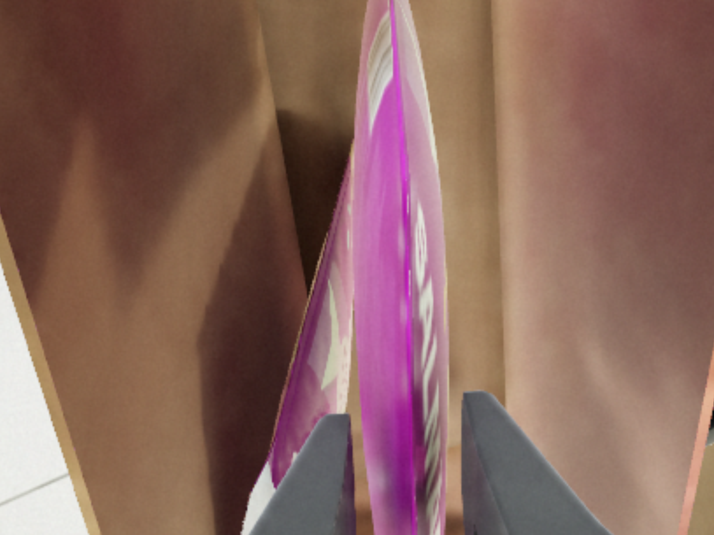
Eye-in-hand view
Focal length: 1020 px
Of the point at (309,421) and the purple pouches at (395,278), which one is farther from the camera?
The point at (309,421).

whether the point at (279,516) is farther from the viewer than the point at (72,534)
Nope.

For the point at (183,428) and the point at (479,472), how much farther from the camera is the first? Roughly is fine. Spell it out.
Four inches.

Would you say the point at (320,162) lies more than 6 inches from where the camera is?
Yep.

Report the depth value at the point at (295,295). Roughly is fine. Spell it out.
Thirteen inches.

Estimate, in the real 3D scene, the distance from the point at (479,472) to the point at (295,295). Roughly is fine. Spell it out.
Nine inches.

